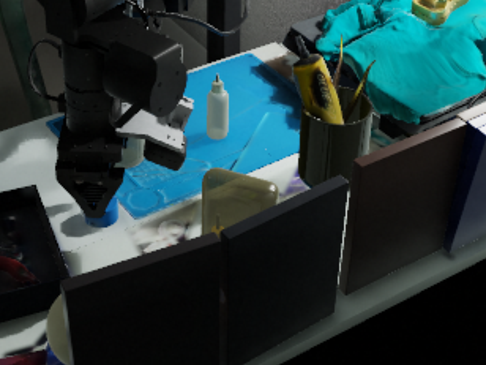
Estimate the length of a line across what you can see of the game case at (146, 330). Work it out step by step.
Physical span ≈ 13.4 cm
Opposite edges: (69, 355), (219, 307)
Apparent span = sqrt((219 - 69)^2 + (355 - 307)^2) = 157 px
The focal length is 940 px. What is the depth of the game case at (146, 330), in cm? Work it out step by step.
Depth = focal length * physical span / apparent span = 940 * 13.4 / 157 = 80.2 cm
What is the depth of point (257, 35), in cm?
207.9
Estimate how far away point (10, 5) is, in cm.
206.0
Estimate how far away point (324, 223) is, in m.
0.863
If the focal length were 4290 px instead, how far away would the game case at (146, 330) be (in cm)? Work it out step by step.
Depth = focal length * physical span / apparent span = 4290 * 13.4 / 157 = 366.2 cm
